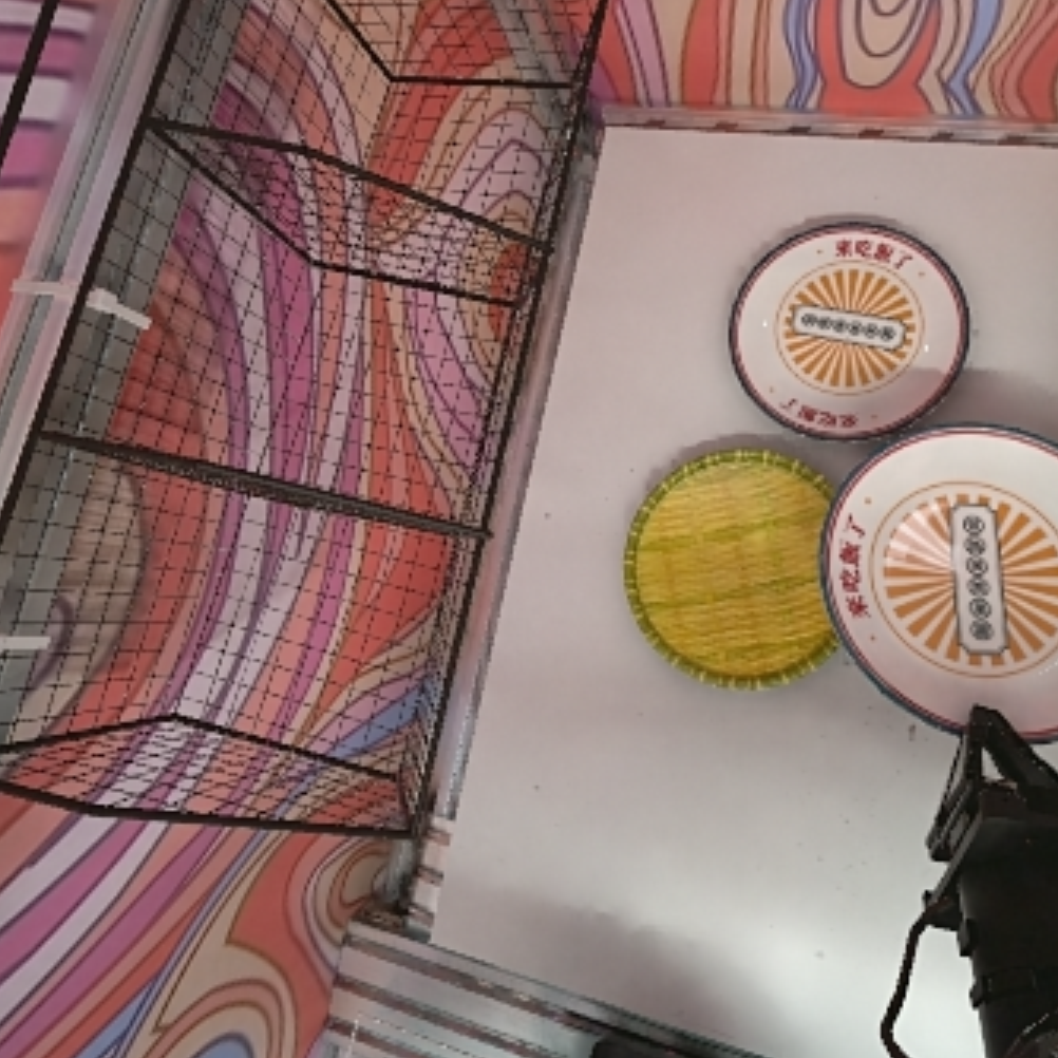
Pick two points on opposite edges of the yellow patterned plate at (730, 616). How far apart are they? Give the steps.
Physical size ≈ 17.7 cm
Opposite edges: (726, 450), (736, 689)
Apparent size = √((736 - 726)² + (689 - 450)²) = 239 px
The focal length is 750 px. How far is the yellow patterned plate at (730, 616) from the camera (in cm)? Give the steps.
Distance = focal length × physical size / apparent size = 750 × 17.7 / 239 = 55.5 cm
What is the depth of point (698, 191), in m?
0.648
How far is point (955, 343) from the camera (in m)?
0.561
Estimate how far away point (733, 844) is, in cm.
54.1
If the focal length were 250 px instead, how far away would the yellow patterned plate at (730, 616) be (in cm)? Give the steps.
Distance = focal length × physical size / apparent size = 250 × 17.7 / 239 = 18.5 cm
